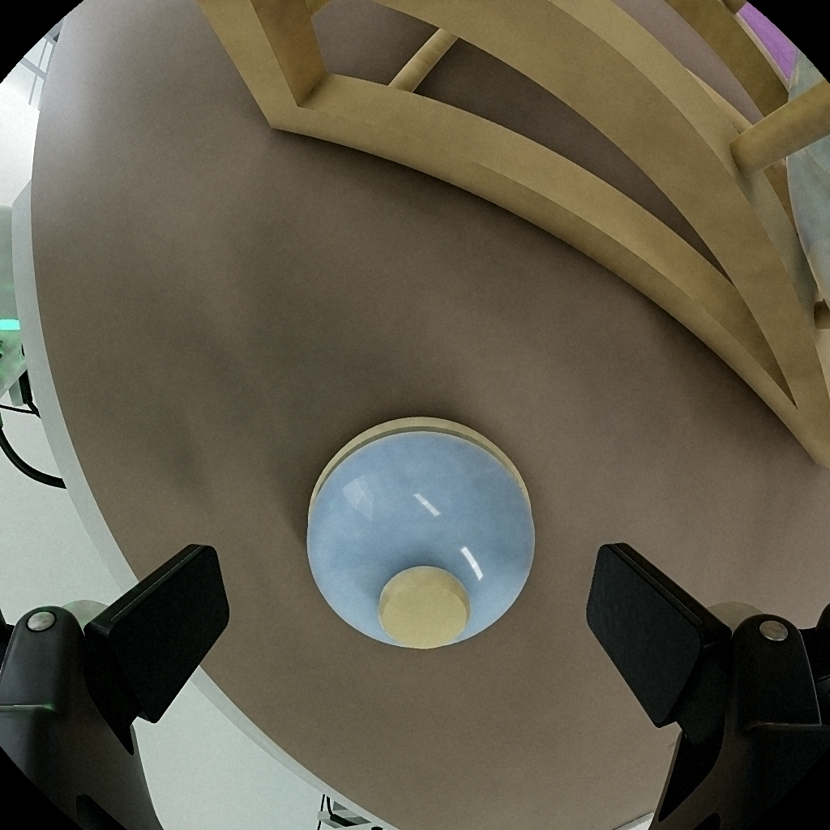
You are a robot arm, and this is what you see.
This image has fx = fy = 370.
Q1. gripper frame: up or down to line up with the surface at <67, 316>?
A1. up

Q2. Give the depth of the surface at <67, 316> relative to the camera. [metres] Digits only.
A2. 0.103

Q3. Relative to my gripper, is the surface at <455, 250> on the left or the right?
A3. right

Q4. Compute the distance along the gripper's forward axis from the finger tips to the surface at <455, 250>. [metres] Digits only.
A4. 0.028

